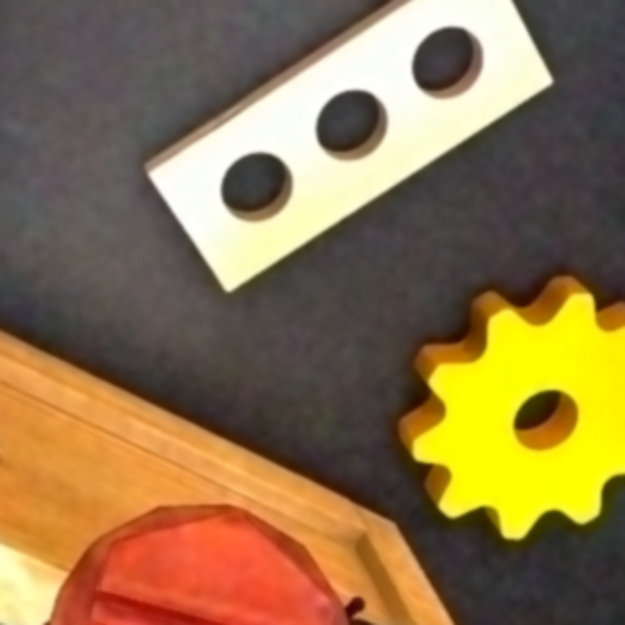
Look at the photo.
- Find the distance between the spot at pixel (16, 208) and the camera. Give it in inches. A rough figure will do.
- Roughly 11 inches.
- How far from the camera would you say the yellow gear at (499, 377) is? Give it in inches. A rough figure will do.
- Roughly 12 inches from the viewpoint.
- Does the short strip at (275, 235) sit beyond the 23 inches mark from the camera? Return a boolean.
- false
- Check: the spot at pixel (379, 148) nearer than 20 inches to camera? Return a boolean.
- true
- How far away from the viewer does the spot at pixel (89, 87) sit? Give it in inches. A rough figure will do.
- Depth: 11 inches.
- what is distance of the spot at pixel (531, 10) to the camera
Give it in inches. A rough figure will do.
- Around 12 inches.
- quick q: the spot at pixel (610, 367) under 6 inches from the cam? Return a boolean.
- false
